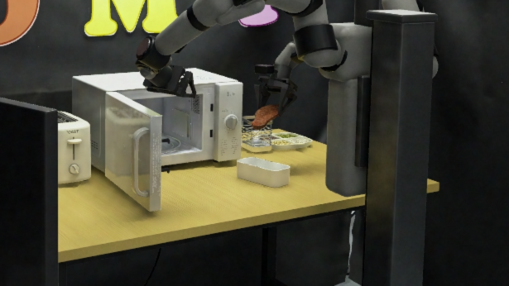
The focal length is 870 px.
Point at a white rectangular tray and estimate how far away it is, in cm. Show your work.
Pixel: (245, 165)
Opposite edges: (236, 165), (289, 178)
Apparent size = √((289 − 236)² + (178 − 165)²) = 55 px
True size ≈ 15.9 cm
Depth = focal length × true size / apparent size = 870 × 15.9 / 55 = 251.5 cm
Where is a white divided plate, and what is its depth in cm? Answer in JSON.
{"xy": [299, 145], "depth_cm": 285.1}
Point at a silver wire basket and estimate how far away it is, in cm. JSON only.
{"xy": [253, 147], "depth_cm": 276.8}
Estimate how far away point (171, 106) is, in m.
2.746
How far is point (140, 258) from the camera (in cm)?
302.9
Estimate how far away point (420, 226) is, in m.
2.031
